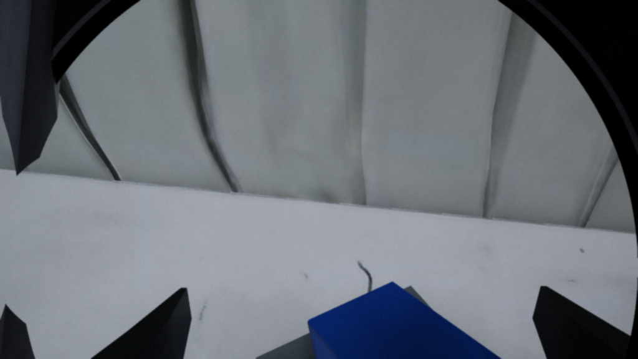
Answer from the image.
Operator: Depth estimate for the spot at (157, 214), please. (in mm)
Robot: 420 millimetres
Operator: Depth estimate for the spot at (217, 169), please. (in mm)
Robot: 440 millimetres
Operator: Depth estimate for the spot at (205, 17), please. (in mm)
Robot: 352 millimetres
